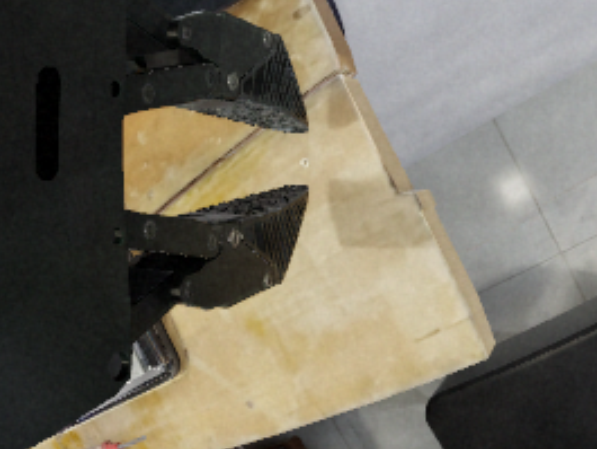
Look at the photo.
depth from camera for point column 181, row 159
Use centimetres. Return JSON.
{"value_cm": 27.0}

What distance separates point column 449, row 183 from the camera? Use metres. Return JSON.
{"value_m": 1.300}

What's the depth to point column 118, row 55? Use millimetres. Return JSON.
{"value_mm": 81}

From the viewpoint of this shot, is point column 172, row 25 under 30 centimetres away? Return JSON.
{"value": true}

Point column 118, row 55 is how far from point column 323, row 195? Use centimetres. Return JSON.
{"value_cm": 15.0}

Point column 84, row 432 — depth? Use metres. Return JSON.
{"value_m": 0.384}

